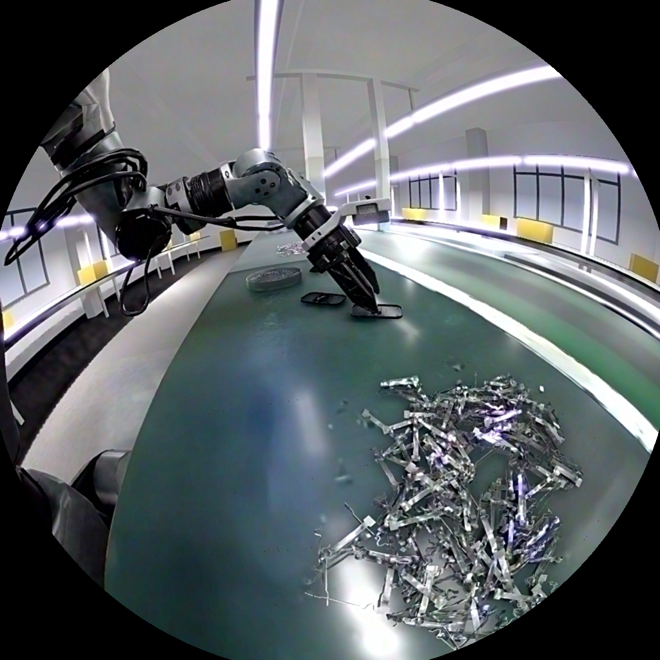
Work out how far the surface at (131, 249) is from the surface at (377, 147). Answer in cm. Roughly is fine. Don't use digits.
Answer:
one hundred fifty-eight centimetres
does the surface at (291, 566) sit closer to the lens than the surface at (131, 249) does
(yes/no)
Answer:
yes
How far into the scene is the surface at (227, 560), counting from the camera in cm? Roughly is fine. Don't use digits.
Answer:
seven centimetres
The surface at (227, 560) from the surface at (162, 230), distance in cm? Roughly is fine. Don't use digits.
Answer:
twenty-six centimetres
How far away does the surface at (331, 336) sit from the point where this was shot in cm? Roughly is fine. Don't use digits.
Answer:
twenty-seven centimetres
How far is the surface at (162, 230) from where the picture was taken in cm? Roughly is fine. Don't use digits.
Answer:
eighteen centimetres
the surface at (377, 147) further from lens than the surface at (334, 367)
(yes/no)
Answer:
yes
